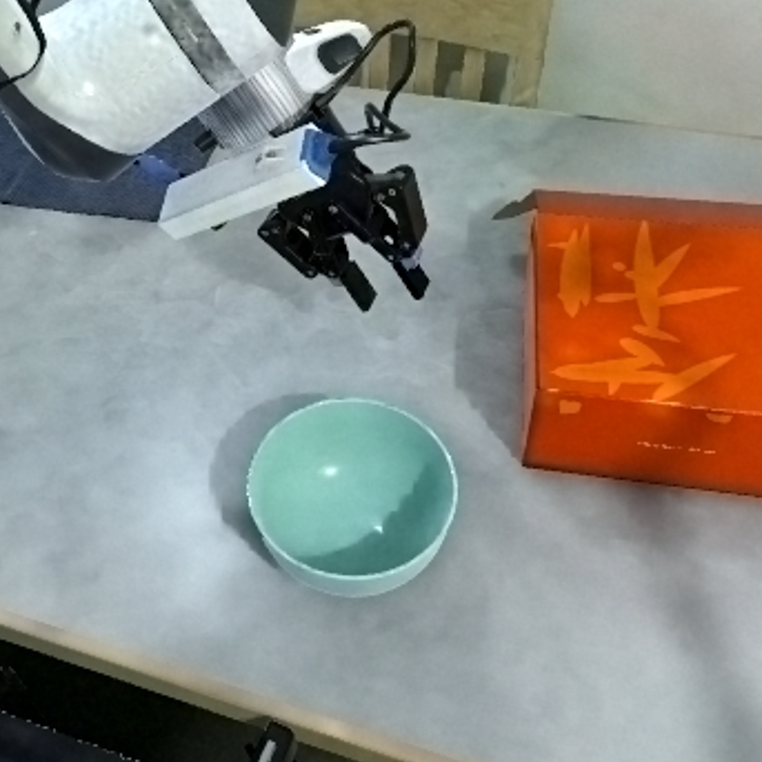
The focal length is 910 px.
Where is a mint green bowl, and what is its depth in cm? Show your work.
Pixel: (343, 458)
Opposite edges: (279, 422), (424, 566)
Apparent span = √((424 − 279)² + (566 − 422)²) = 204 px
True span ≈ 15.3 cm
Depth = focal length × true span / apparent span = 910 × 15.3 / 204 = 68.2 cm
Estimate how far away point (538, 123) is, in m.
1.075
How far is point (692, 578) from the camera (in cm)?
65.9
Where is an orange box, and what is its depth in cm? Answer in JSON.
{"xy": [727, 383], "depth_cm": 65.7}
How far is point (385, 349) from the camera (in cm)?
83.9
